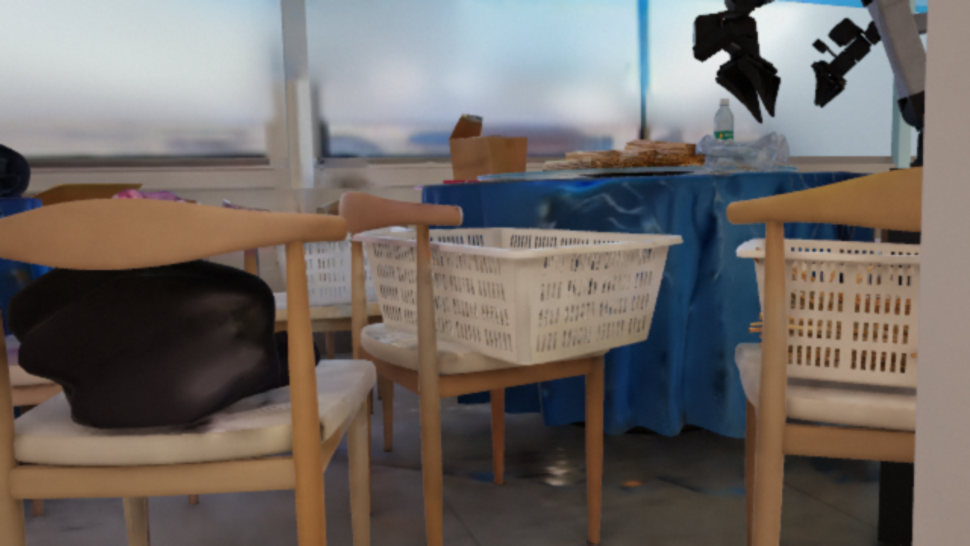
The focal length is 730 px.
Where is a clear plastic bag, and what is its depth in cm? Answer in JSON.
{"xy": [760, 153], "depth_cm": 172.5}
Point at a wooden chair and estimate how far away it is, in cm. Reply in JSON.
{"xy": [402, 355], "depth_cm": 134.6}
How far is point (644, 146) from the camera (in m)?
2.417
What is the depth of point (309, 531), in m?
0.912
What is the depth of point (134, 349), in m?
0.928
